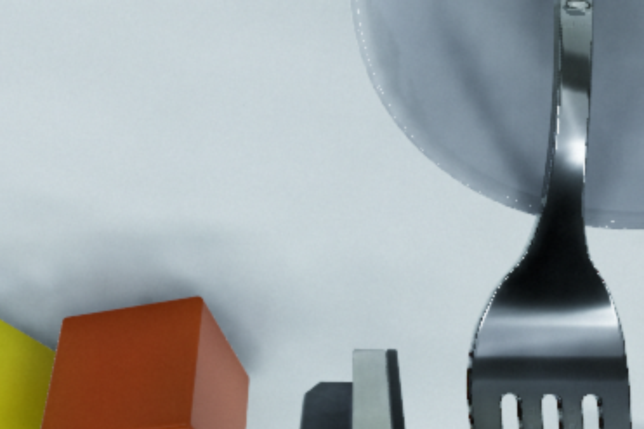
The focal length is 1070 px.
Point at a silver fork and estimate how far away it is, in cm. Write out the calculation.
Pixel: (514, 332)
Endpoints: (472, 333), (621, 324)
Size in pixels = sqrt((621 - 472)^2 + (333 - 324)^2) = 149 px
True size ≈ 2.4 cm
Distance = focal length * true size / size in pixels = 1070 * 2.4 / 149 = 17.2 cm
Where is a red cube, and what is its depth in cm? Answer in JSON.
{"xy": [101, 405], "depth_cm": 32.7}
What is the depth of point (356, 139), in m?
0.290
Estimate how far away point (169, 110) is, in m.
0.282
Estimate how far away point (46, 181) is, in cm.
30.4
